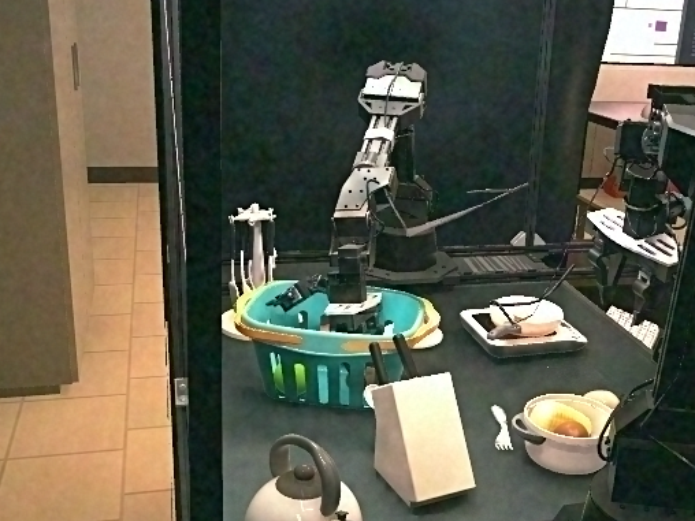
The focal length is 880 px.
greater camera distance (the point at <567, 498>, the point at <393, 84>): the point at <393, 84>
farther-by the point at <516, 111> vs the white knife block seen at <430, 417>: 0.82 metres
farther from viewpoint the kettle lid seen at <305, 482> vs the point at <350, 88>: the point at <350, 88>
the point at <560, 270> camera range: 1.75 metres
